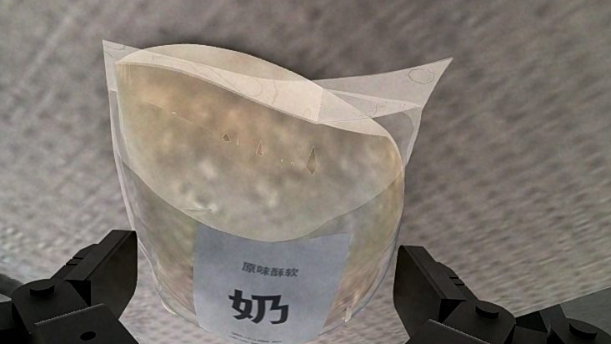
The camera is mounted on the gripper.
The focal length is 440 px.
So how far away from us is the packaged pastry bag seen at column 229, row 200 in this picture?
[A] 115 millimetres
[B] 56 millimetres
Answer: [A] 115 millimetres
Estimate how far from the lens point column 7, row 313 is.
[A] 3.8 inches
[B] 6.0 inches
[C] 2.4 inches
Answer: [A] 3.8 inches
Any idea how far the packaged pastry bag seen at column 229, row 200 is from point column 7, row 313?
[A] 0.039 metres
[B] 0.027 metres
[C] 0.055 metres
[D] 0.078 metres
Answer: [C] 0.055 metres
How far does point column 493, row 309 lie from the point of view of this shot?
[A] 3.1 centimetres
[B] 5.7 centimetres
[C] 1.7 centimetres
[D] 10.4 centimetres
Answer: [D] 10.4 centimetres
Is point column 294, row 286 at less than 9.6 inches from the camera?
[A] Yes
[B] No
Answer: [A] Yes
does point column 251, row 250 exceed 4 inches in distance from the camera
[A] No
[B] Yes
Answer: [B] Yes
